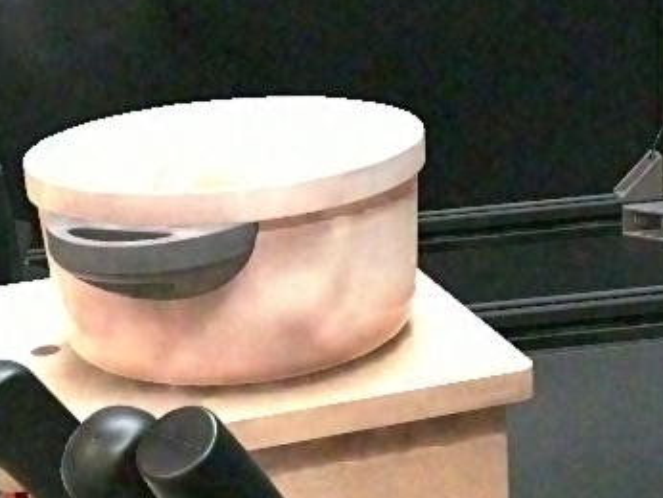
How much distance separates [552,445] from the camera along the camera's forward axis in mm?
635

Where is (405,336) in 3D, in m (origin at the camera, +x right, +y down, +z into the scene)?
(0.022, 0.026, 0.453)

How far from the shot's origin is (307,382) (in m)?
0.42

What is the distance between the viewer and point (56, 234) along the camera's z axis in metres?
0.40

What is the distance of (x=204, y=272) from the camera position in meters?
0.39

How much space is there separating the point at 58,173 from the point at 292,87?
431 millimetres

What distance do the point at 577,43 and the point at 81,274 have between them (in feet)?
1.84

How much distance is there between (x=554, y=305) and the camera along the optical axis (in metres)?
0.74

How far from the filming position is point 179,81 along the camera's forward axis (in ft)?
2.92

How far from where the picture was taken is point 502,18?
88.5cm

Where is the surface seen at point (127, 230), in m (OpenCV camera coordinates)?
(-0.052, -0.005, 0.395)

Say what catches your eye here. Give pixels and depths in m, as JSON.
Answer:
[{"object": "toy pot", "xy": [223, 309], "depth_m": 0.406}]

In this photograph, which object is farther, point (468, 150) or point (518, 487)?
point (468, 150)

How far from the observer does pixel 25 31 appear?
0.89m

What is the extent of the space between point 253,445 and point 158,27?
0.51 metres

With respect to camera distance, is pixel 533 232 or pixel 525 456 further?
pixel 533 232

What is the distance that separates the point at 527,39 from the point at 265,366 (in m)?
0.52

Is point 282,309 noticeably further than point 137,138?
No
